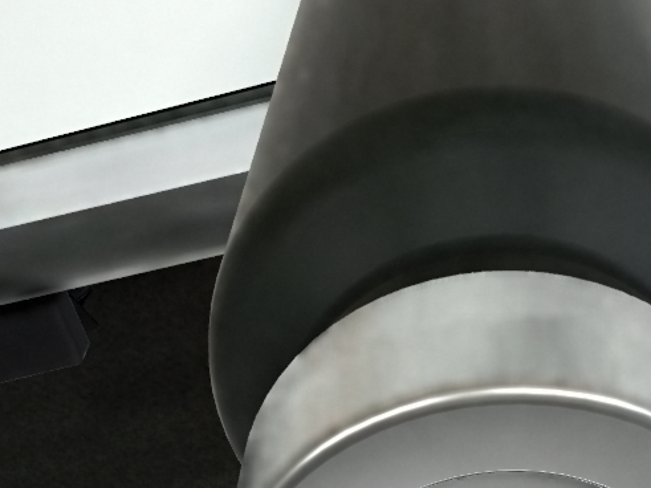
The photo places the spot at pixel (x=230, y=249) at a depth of 173 millimetres.
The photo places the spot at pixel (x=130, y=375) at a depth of 1332 millimetres.
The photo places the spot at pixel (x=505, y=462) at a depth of 124 millimetres.
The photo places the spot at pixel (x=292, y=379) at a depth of 141 millimetres.
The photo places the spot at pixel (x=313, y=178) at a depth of 163 millimetres.
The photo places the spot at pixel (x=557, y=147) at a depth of 157 millimetres.
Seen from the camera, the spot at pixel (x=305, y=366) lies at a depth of 141 millimetres.
